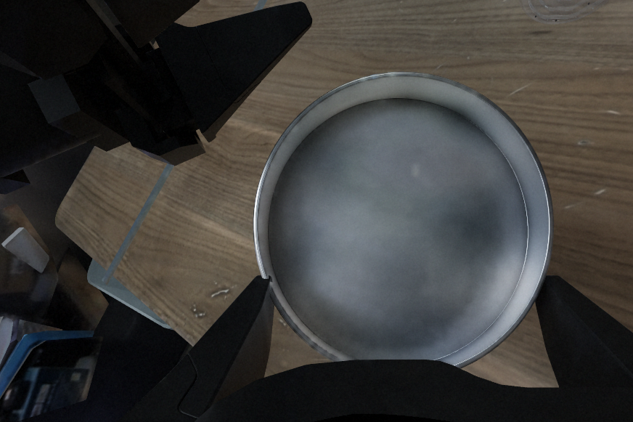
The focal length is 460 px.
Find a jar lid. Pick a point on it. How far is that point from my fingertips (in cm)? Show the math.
Where the fingertips would meet: pixel (400, 288), depth ≈ 13.3 cm
Jar lid: pixel (418, 239), depth ≈ 14.2 cm
Forward = object depth - fingertip depth = 14.2 - 13.3 = 0.9 cm
Right of the fingertips ≈ 0.6 cm
Down from the fingertips ≈ -1.4 cm
Straight-line distance = √(forward² + right² + down²) = √(0.9² + 0.6² + (-1.4)²) = 1.8 cm
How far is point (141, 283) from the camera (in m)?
0.481
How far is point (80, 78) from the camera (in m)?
0.174
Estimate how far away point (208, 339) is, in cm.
10.3
